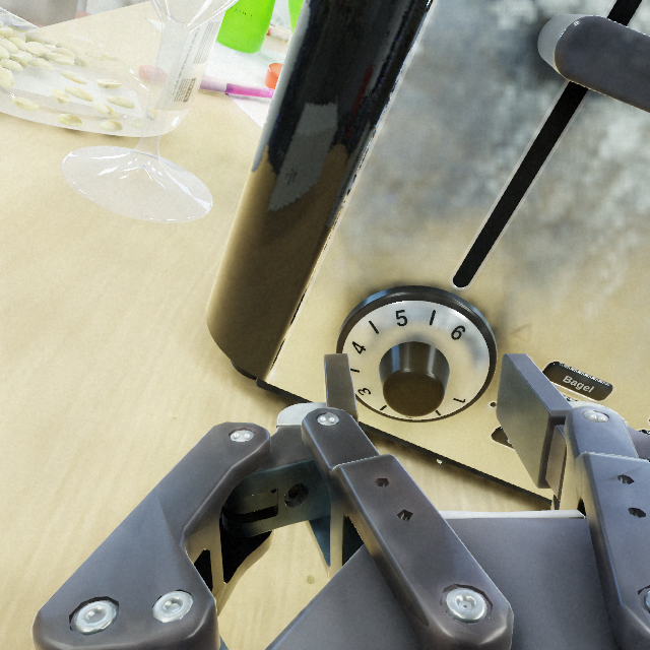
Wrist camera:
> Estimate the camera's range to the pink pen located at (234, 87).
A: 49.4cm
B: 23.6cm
A
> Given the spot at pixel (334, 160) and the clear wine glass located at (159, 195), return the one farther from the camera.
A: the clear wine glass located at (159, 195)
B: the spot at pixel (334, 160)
A
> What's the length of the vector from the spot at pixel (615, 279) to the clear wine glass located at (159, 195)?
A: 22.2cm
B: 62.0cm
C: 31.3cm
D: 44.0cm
A
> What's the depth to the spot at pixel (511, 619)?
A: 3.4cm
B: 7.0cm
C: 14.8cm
B
